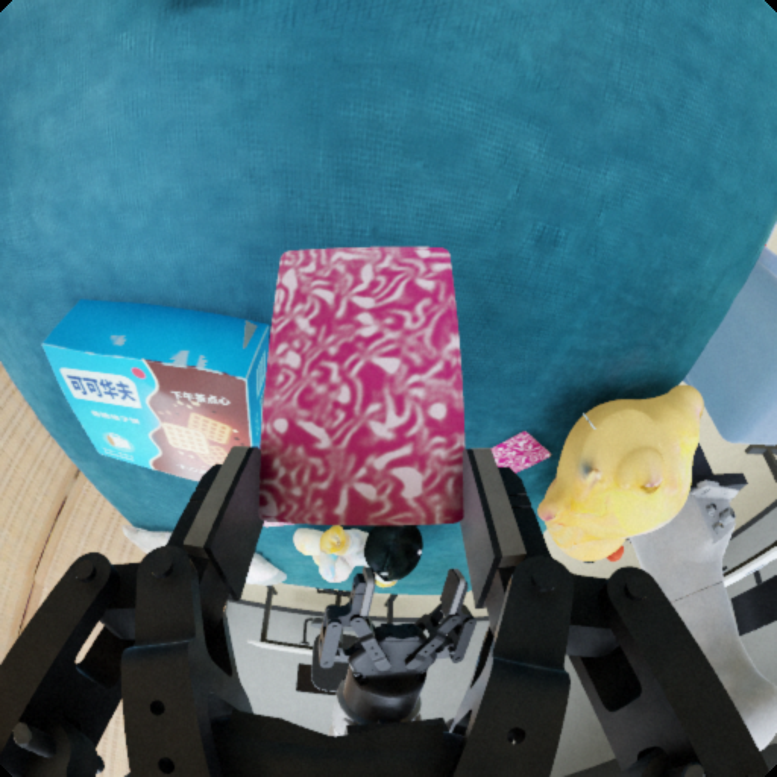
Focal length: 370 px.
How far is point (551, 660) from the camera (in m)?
0.043
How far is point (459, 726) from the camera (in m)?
0.048
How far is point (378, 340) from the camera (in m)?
0.108
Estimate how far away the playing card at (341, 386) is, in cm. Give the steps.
Actual span ≈ 5.7 cm
Edges: (265, 386), (462, 386)
Apparent span = 462 − 265 = 197 px
Distance from the camera = focal length × actual span ÷ apparent span = 370 × 5.7 ÷ 197 = 10.7 cm
